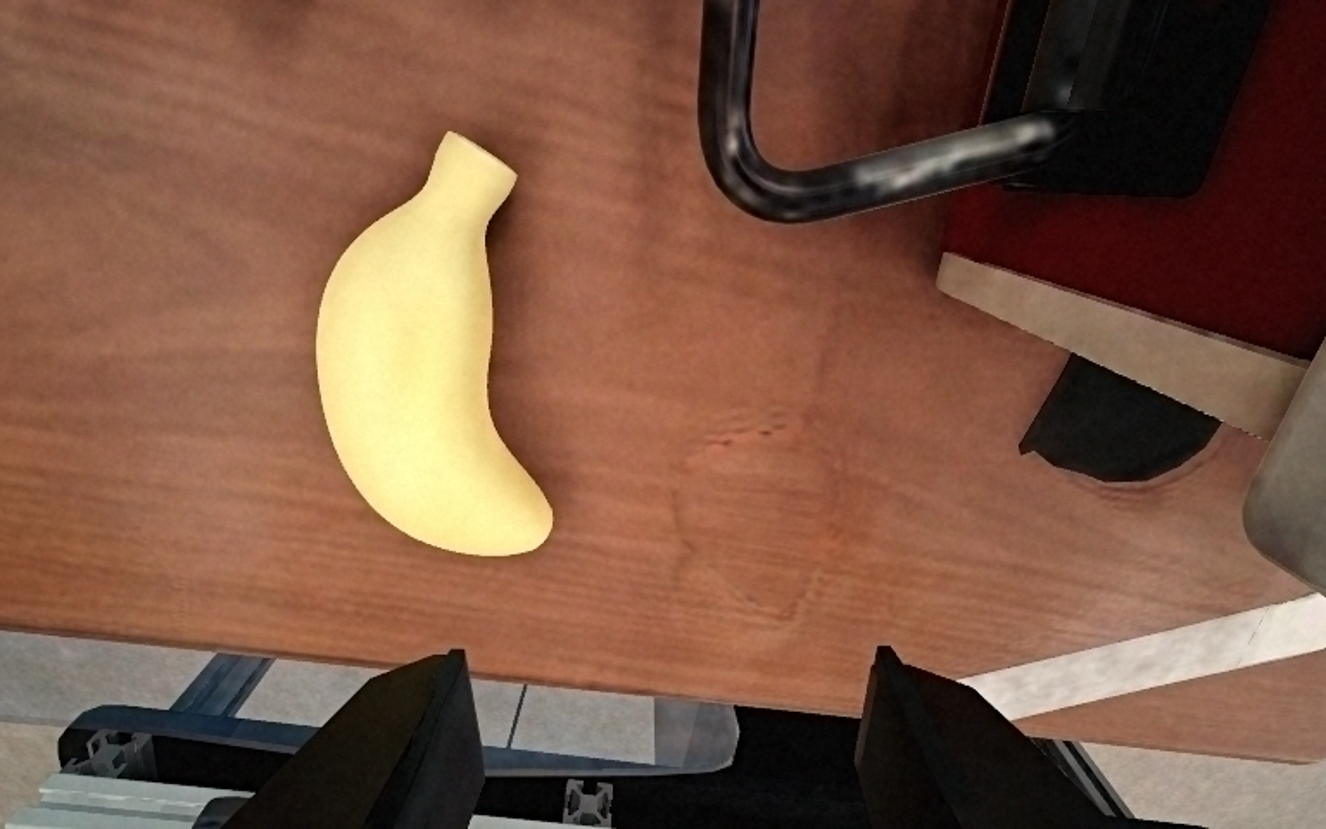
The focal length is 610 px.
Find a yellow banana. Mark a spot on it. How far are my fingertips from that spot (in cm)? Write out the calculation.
Where the fingertips would meet: at (671, 694), depth ≈ 8.6 cm
Yellow banana: at (413, 437), depth ≈ 12.4 cm
Ahead = object depth - fingertip depth = 12.4 - 8.6 = 3.8 cm
Right of the fingertips ≈ -5.2 cm
Down from the fingertips ≈ -3.5 cm
Distance = √(ahead² + right² + down²) = √(3.8² + (-5.2)² + (-3.5)²) = 7.3 cm
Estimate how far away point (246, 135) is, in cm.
12.8
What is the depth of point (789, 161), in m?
0.133
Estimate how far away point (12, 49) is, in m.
0.121
